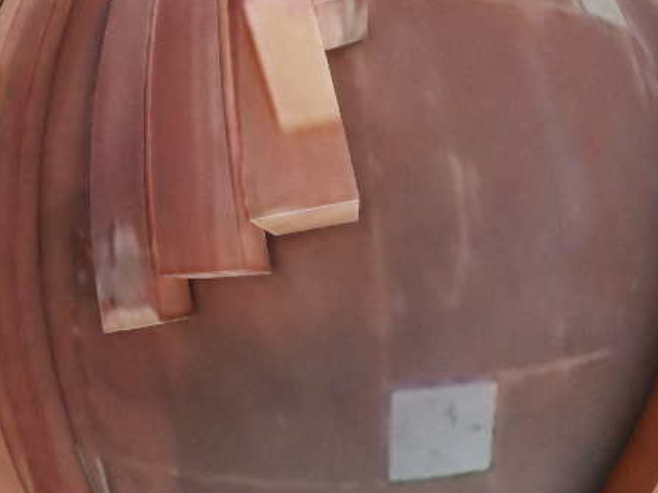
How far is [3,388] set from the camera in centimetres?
17.7

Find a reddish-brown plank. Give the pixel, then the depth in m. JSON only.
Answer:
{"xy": [36, 48], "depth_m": 0.215}

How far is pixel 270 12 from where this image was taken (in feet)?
0.552

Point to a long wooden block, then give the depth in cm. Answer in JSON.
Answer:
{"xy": [273, 125], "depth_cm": 16.0}

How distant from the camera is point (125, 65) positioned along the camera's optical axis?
0.184 meters

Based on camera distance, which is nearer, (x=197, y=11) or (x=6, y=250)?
(x=197, y=11)

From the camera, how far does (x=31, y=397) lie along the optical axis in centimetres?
18.0

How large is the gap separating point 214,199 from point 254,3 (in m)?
0.126

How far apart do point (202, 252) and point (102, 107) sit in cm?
13.4

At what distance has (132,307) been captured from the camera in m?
0.166

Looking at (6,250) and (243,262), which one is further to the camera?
(6,250)

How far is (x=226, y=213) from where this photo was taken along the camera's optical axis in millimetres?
155

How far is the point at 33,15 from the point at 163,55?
0.943 feet

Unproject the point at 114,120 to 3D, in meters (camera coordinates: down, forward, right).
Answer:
(-0.079, 0.179, -0.136)

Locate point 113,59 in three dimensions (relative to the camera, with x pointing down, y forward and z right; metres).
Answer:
(-0.132, 0.186, -0.153)

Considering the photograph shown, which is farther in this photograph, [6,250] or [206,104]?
[6,250]

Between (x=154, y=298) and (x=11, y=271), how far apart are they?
16.2cm

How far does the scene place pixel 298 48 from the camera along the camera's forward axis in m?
0.164

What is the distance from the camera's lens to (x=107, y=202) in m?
0.174
